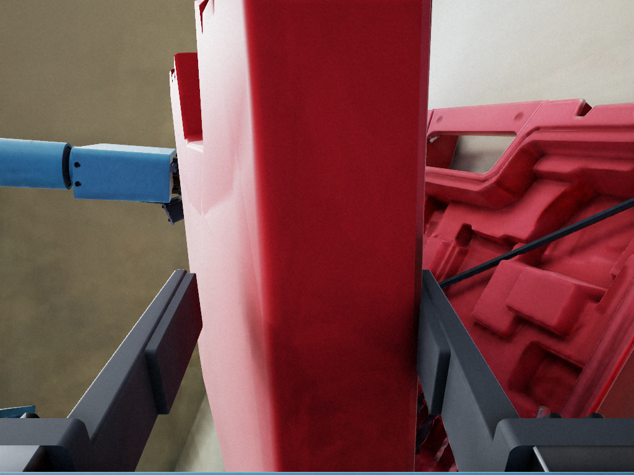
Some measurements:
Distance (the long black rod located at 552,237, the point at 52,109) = 60.8 cm
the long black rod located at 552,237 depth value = 23.8 cm
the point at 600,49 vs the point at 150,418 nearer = the point at 150,418
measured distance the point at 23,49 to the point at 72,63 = 5.5 cm
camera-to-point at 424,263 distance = 30.4 cm
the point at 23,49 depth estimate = 56.3 cm
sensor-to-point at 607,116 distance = 21.1 cm
